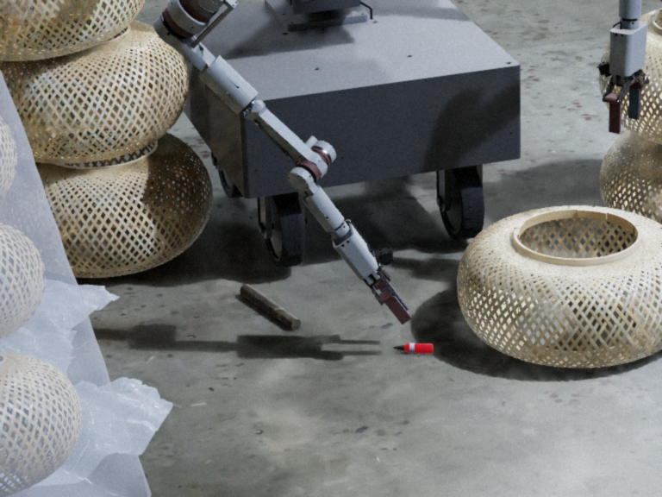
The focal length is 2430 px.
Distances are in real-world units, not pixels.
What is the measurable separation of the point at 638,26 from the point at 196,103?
0.967 m

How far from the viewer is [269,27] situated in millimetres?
4893

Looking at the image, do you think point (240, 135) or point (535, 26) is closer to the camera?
point (240, 135)

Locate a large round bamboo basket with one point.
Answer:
[503, 245]

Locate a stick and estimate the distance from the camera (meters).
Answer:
(273, 311), 4.557 meters

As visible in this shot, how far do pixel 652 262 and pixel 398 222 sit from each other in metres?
0.778

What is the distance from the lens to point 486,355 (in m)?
4.398

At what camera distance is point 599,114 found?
17.955 feet

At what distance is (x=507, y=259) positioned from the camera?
435.3 centimetres

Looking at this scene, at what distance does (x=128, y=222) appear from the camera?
4.642 metres

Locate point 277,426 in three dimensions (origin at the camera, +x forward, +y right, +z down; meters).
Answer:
(4.178, -0.091, 0.306)

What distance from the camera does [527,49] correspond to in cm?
588.4

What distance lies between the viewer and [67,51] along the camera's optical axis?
456.0 centimetres

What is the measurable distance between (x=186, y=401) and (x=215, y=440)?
156 mm

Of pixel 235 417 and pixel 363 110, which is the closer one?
pixel 235 417

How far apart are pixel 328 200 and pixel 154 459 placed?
0.569 m

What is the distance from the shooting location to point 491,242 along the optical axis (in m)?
4.420

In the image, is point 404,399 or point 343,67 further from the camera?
point 343,67

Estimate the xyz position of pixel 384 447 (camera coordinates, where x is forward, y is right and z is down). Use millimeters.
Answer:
(4097, 89, 335)

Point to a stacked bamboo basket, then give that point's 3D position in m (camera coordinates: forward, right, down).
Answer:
(119, 15), at (4.560, -0.397, -0.438)
